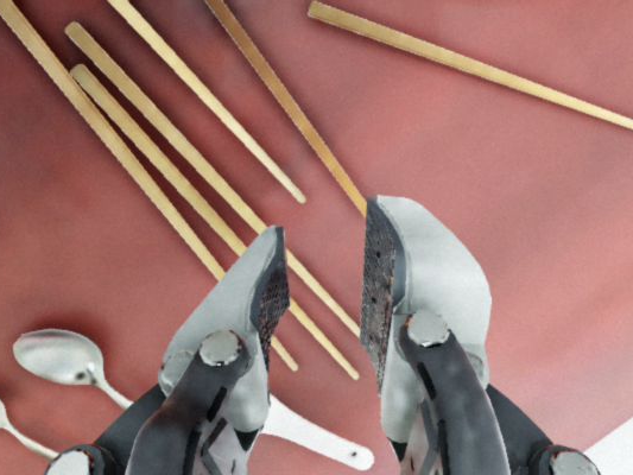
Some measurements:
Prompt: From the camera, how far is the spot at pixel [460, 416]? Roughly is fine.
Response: ~6 centimeters

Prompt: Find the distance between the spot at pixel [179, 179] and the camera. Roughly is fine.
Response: ~22 centimeters

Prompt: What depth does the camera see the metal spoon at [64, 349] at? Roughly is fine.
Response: ~24 centimeters

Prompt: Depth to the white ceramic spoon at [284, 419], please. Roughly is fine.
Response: ~28 centimeters

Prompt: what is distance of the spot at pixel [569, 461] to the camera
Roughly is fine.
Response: ~7 centimeters

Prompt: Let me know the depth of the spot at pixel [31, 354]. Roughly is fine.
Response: ~24 centimeters

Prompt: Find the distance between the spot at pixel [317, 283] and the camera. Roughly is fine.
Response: ~25 centimeters

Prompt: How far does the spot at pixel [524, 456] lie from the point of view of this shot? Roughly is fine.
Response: ~8 centimeters

